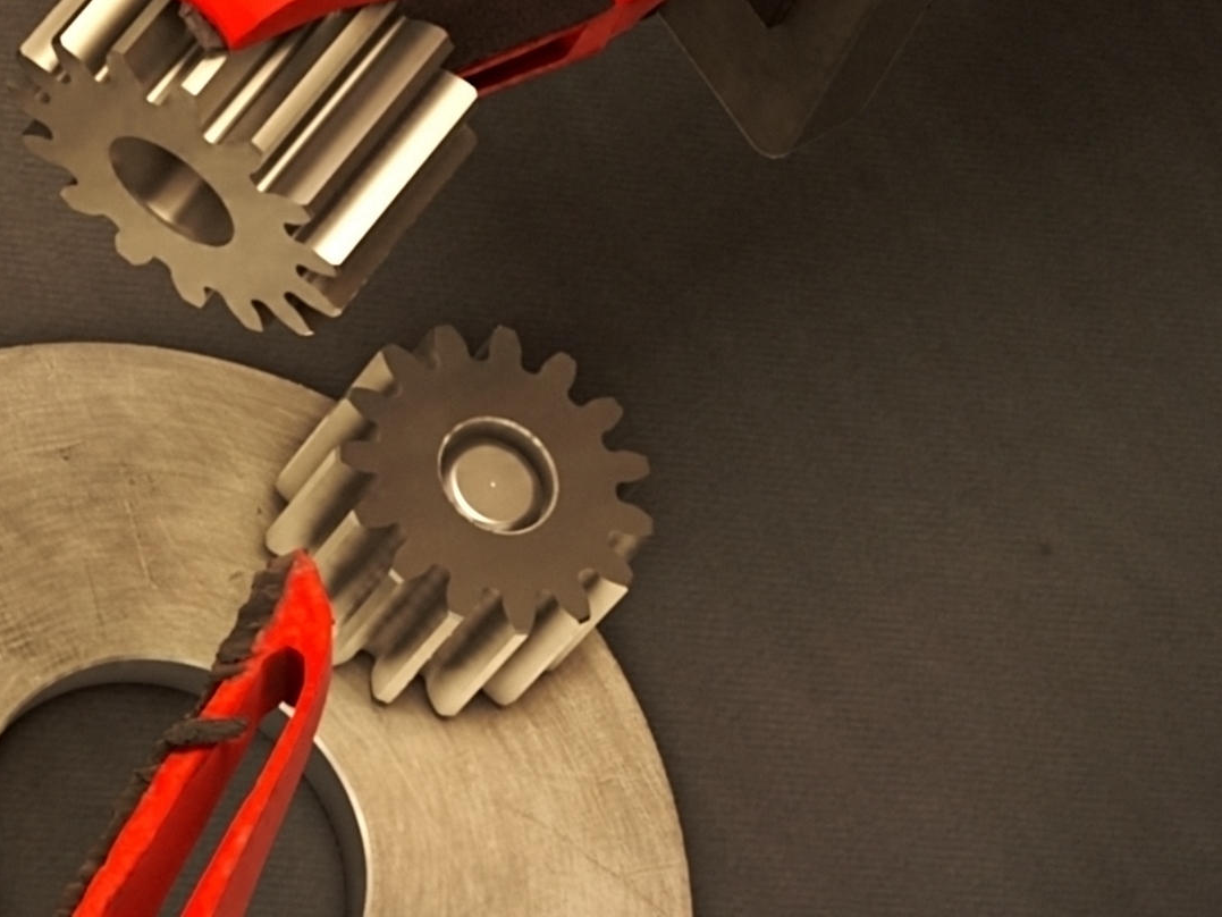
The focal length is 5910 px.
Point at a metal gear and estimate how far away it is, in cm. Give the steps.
Pixel: (490, 614)
Opposite edges: (337, 403), (584, 635)
Apparent span = sqrt((584 - 337)^2 + (635 - 403)^2) = 339 px
Actual span: about 4.1 cm
Distance from the camera = focal length * actual span / apparent span = 5910 * 4.1 / 339 = 71.5 cm
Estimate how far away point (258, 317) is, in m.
0.615
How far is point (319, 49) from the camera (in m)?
0.593
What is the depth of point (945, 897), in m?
0.765
